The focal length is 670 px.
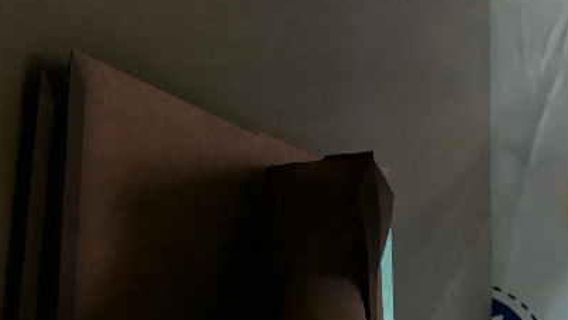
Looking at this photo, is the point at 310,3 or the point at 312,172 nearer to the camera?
the point at 312,172

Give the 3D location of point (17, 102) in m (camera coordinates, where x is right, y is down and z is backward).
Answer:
(-0.041, -0.009, -0.109)

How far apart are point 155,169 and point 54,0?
0.03m

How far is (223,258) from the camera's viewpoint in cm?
14.8

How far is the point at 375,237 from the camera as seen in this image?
9.4 cm

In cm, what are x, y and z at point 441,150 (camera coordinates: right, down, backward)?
(10.7, -0.7, -45.0)

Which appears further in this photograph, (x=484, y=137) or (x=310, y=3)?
(x=484, y=137)

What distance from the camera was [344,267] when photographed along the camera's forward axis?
9.6cm

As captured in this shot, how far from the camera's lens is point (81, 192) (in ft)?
0.34

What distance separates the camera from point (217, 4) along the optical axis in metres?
0.17

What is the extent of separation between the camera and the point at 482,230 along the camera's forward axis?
662 mm

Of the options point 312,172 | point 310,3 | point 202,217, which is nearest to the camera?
point 312,172

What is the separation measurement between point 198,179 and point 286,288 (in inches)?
1.22

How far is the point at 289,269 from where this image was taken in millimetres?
141

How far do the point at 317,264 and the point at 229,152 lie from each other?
0.197 ft

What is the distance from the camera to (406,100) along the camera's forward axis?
35.4cm

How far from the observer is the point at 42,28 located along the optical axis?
11.4 cm

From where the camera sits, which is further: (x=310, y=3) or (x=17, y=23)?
(x=310, y=3)

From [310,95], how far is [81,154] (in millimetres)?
128

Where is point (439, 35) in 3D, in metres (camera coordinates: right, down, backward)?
(0.102, -0.081, -0.441)

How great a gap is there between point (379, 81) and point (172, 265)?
0.645ft

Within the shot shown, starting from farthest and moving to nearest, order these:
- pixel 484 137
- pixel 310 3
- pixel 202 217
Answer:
pixel 484 137 > pixel 310 3 > pixel 202 217

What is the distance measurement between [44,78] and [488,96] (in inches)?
25.60
